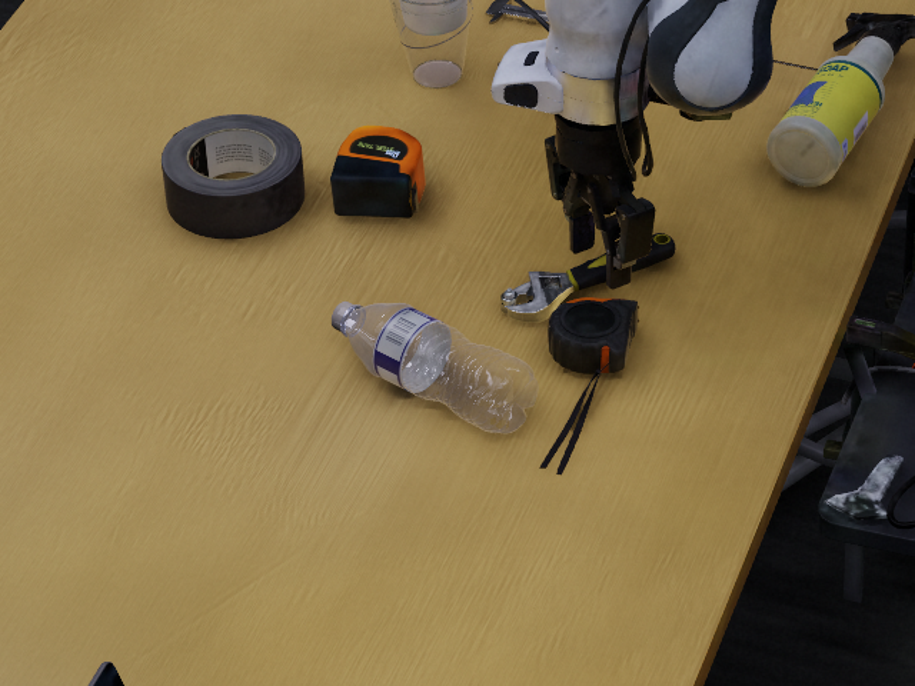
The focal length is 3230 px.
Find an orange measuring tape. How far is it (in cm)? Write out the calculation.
Location: (386, 163)
Edge pixels: (376, 217), (380, 125)
Span in the image = sqrt((380 - 376)^2 + (217 - 125)^2) = 92 px
Actual span ≈ 8.7 cm
Distance from the camera = focal length * actual span / span in the image = 3230 * 8.7 / 92 = 305.4 cm
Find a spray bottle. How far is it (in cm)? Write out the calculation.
Location: (834, 129)
Edge pixels: (805, 87), (864, 131)
Span in the image = sqrt((864 - 805)^2 + (131 - 87)^2) = 74 px
Actual span ≈ 6.7 cm
Distance from the camera = focal length * actual span / span in the image = 3230 * 6.7 / 74 = 292.4 cm
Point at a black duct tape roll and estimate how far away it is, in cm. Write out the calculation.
Location: (258, 196)
Edge pixels: (162, 176), (304, 176)
Span in the image = 304 - 162 = 142 px
Actual span ≈ 12.8 cm
Distance from the camera = focal length * actual span / span in the image = 3230 * 12.8 / 142 = 291.2 cm
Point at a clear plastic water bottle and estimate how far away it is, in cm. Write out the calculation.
Location: (438, 370)
Edge pixels: (420, 397), (454, 328)
Span in the image = sqrt((454 - 420)^2 + (397 - 328)^2) = 77 px
Actual span ≈ 6.5 cm
Distance from the camera = focal length * actual span / span in the image = 3230 * 6.5 / 77 = 272.7 cm
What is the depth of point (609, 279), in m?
2.801
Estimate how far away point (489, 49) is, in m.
3.136
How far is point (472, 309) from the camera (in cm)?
282.4
